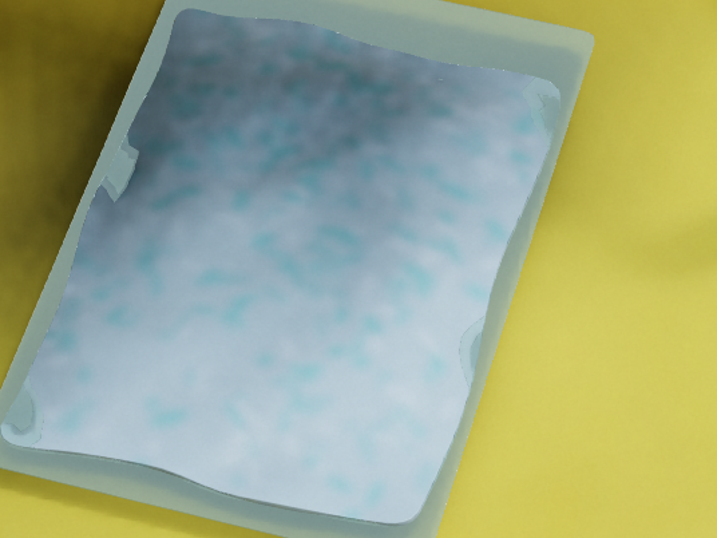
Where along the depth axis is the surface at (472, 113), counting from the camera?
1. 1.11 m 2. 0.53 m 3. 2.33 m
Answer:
2
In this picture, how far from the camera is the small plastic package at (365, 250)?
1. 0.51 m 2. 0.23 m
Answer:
1
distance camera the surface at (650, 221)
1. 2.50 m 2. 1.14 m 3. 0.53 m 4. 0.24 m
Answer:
3
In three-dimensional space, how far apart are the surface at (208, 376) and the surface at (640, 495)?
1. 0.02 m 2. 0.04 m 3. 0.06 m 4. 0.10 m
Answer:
3
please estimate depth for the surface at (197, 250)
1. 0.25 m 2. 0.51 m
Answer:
2
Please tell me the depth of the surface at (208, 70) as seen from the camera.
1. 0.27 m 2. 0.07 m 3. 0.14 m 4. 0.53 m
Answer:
4
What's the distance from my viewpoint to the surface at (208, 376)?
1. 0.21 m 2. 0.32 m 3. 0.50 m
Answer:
3
